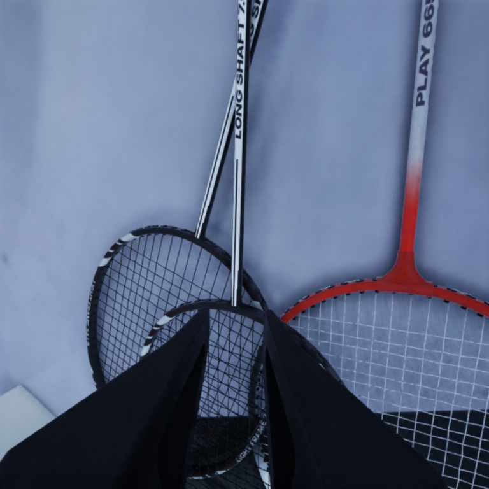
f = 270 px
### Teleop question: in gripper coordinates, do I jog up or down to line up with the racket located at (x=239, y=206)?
up

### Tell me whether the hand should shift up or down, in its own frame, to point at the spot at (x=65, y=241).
down

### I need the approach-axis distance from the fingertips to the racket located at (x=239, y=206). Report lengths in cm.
6.7

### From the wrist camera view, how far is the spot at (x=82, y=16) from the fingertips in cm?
27.4

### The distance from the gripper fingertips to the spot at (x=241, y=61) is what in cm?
13.5

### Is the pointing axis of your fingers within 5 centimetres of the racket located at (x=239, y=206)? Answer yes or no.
Yes

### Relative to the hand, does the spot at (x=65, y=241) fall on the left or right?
left

